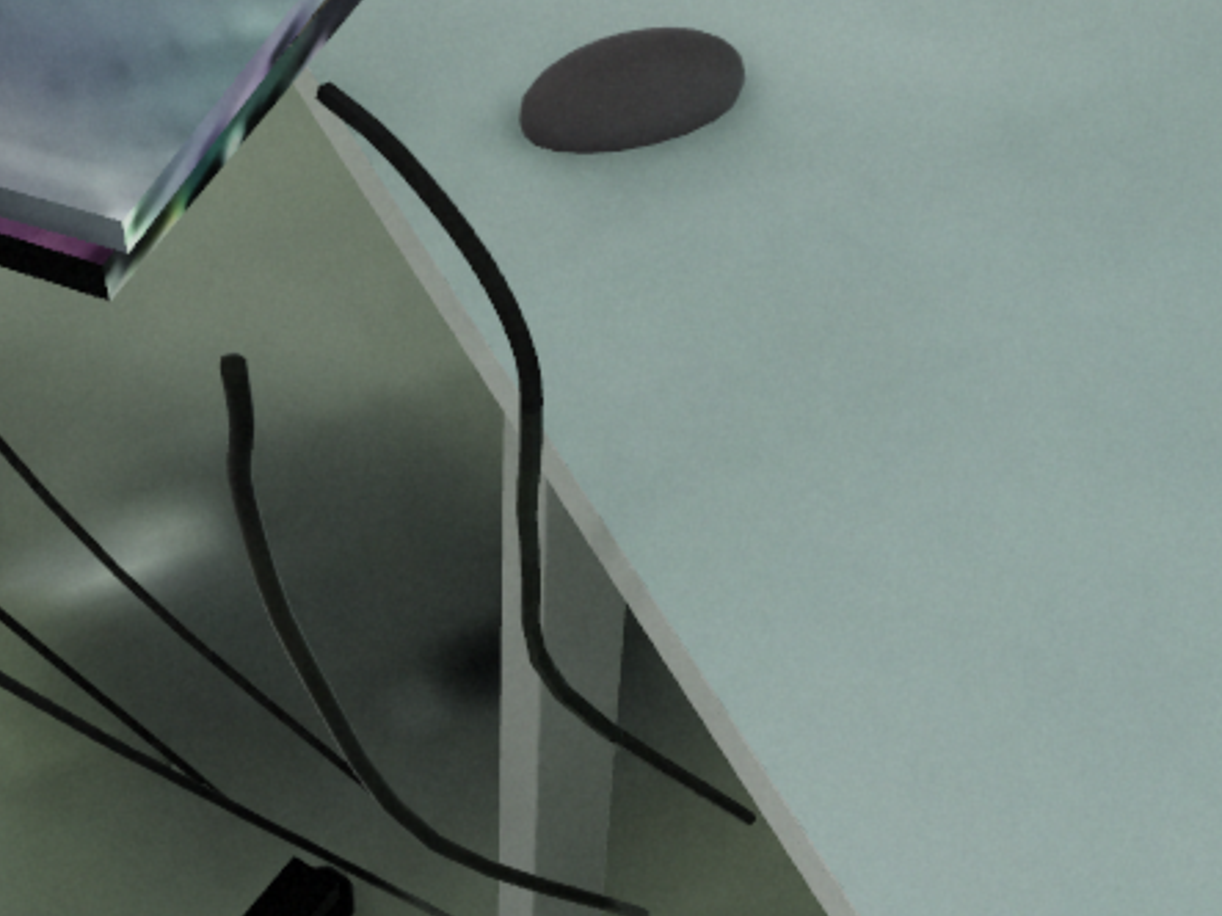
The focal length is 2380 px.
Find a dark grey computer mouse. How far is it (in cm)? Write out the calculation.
Position in the image: (668, 73)
Endpoints: (518, 112), (744, 67)
Apparent span = √((744 - 518)² + (112 - 67)²) = 230 px
Real span ≈ 10.0 cm
Depth = focal length × real span / apparent span = 2380 × 10.0 / 230 = 103.5 cm
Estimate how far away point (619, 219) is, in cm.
98.1
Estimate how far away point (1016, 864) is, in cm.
81.3
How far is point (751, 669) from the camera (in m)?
0.848
